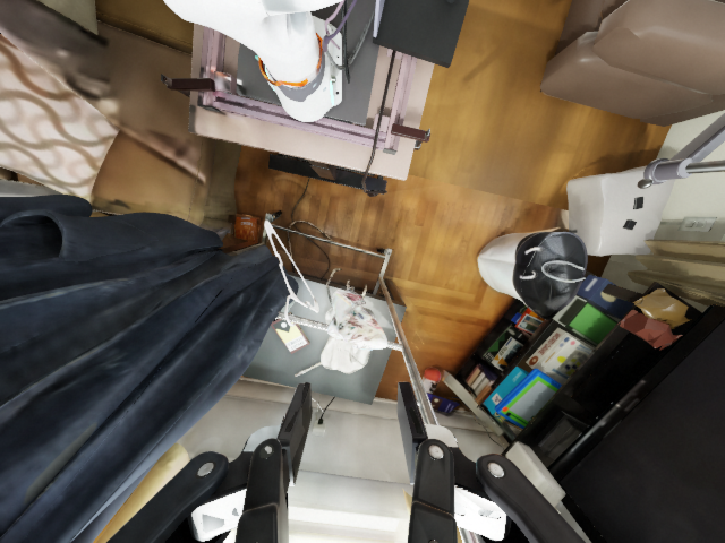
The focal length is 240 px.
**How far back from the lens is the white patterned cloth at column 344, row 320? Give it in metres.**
In this image, the depth of the white patterned cloth at column 344, row 320 is roughly 0.671 m.

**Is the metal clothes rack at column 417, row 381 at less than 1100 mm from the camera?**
yes

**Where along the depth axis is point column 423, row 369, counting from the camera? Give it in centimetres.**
From the lens, point column 423, row 369 is about 169.9 cm away.

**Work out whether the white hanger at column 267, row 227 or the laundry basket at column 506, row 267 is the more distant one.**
Seen from the camera, of the white hanger at column 267, row 227 and the laundry basket at column 506, row 267 the further one is the laundry basket.

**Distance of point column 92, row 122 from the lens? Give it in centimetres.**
Point column 92, row 122 has a depth from the camera of 79.9 cm.

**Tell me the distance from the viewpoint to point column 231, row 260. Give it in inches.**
From where the picture was taken, point column 231, row 260 is about 28.4 in away.

